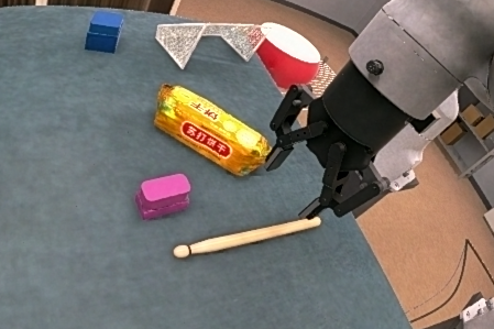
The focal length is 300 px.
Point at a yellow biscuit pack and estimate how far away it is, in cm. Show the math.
Position in the image: (231, 149)
Edge pixels: (196, 150), (221, 110)
Size in the image = sqrt((221 - 196)^2 + (150 - 110)^2) = 47 px
True size: about 7.1 cm
Depth = focal length * true size / size in the image = 300 * 7.1 / 47 = 45.3 cm
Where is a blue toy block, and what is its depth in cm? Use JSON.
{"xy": [106, 26], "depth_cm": 40.0}
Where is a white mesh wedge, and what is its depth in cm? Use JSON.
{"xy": [164, 26], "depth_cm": 51.1}
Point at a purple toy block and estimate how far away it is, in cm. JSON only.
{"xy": [153, 201], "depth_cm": 31.1}
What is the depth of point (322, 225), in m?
0.49
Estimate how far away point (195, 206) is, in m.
0.38
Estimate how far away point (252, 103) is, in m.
0.58
